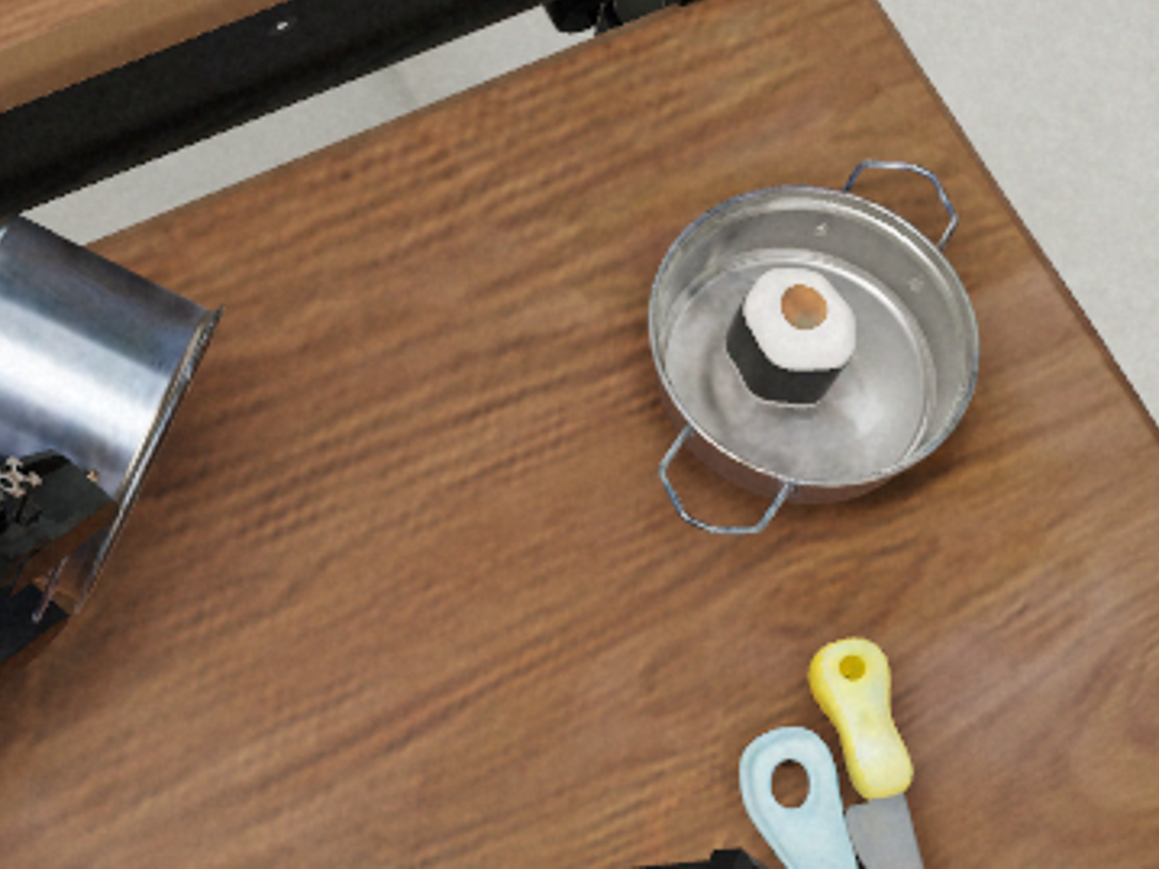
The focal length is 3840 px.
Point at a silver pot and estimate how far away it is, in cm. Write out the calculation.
Pixel: (921, 344)
Edges: (655, 376), (974, 316)
Size in the image = sqrt((974 - 655)**2 + (376 - 316)**2) = 325 px
Physical size ~ 10.1 cm
Distance = focal length * physical size / size in the image = 3840 * 10.1 / 325 = 119.3 cm
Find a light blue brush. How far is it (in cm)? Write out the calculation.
Pixel: (795, 828)
Edges: (749, 814), (838, 793)
Size in the image = sqrt((838 - 749)**2 + (814 - 793)**2) = 91 px
Physical size ~ 2.8 cm
Distance = focal length * physical size / size in the image = 3840 * 2.8 / 91 = 118.2 cm
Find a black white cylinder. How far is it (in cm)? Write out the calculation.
Pixel: (786, 331)
Edges: (753, 396), (826, 281)
Size in the image = sqrt((826 - 753)**2 + (396 - 281)**2) = 136 px
Physical size ~ 4.2 cm
Distance = focal length * physical size / size in the image = 3840 * 4.2 / 136 = 118.6 cm
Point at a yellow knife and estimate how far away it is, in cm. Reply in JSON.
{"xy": [870, 776], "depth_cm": 111.1}
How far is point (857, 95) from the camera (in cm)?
123.6
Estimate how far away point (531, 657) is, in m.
1.131
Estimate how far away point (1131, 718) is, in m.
1.145
